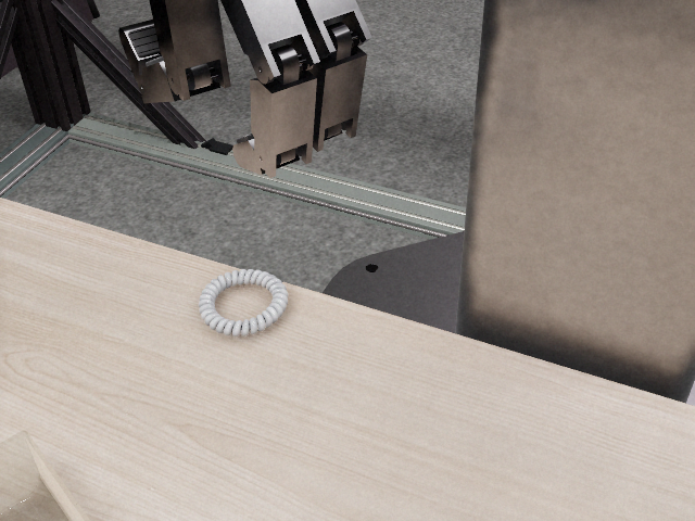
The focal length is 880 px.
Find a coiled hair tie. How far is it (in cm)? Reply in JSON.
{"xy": [280, 293], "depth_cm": 52.6}
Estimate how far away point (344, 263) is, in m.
1.49
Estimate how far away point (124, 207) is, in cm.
160.8
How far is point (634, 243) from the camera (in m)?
0.44
